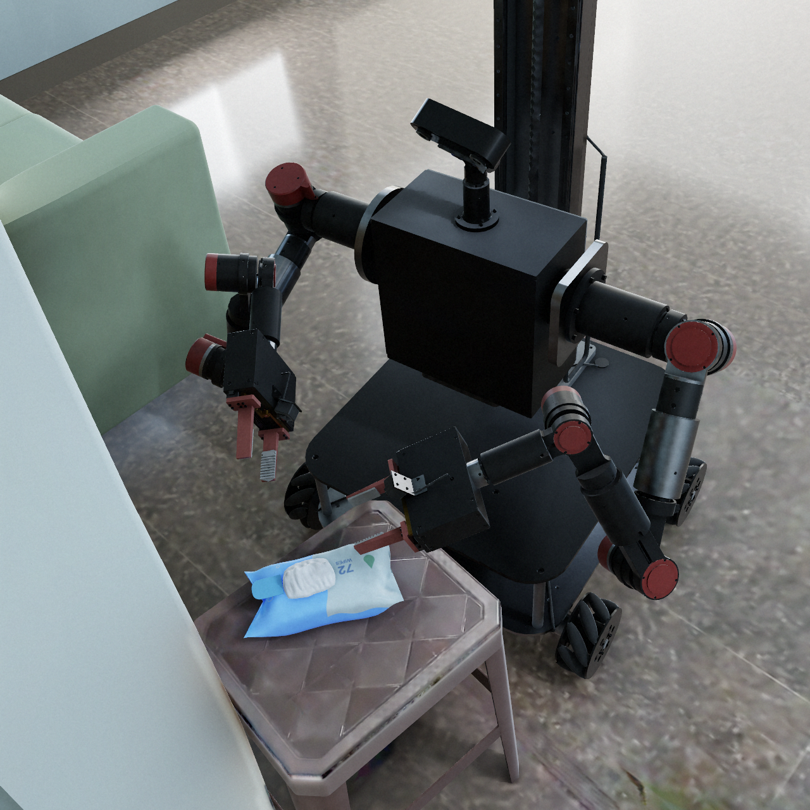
The white wet wipe at pixel 309,573 lies at roughly 1.3 m from the camera.
